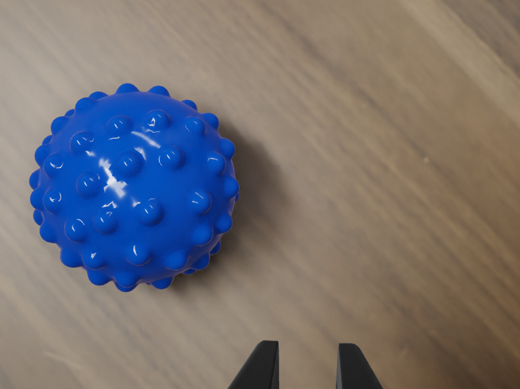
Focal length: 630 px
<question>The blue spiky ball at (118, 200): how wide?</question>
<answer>5.8 centimetres.</answer>
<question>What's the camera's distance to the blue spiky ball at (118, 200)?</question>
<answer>16.5 centimetres.</answer>
